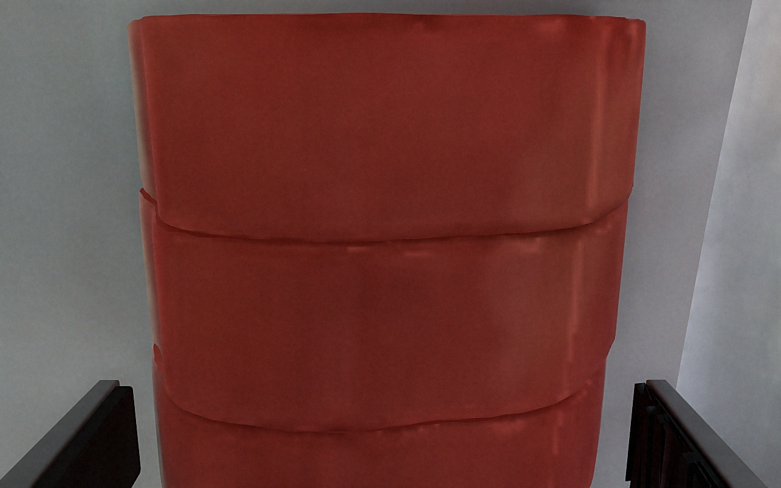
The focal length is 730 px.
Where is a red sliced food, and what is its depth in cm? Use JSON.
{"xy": [475, 140], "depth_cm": 10.2}
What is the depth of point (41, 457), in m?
0.115
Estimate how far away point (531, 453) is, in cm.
11.9
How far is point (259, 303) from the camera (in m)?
0.106
